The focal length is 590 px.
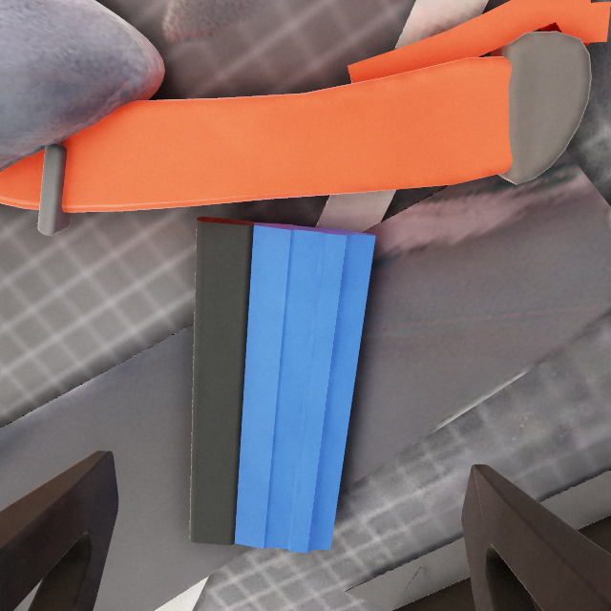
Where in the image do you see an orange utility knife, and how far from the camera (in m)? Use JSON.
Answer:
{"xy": [489, 115], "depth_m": 0.117}

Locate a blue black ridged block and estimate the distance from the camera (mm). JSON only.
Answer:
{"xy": [244, 368], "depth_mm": 153}

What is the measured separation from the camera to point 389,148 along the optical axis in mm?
120

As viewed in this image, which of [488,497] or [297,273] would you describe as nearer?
[488,497]

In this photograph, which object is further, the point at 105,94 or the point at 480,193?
the point at 480,193

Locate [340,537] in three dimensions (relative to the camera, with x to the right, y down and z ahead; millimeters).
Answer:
(11, 73, 186)

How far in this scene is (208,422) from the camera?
0.159m

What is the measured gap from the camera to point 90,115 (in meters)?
0.118

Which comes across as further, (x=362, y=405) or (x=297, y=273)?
(x=362, y=405)

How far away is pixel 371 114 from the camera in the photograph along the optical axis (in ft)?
0.389

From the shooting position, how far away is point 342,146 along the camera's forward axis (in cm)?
12.1

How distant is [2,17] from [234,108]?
0.144ft

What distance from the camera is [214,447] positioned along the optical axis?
0.162 meters

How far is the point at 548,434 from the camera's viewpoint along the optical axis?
169 millimetres

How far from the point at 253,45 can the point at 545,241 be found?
83 mm

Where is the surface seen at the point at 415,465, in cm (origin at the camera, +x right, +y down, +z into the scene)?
(3.3, 4.7, 17.5)

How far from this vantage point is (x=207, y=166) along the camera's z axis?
4.90 inches

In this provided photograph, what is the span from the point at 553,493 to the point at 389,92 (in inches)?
5.07

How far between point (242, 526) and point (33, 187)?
0.109 m
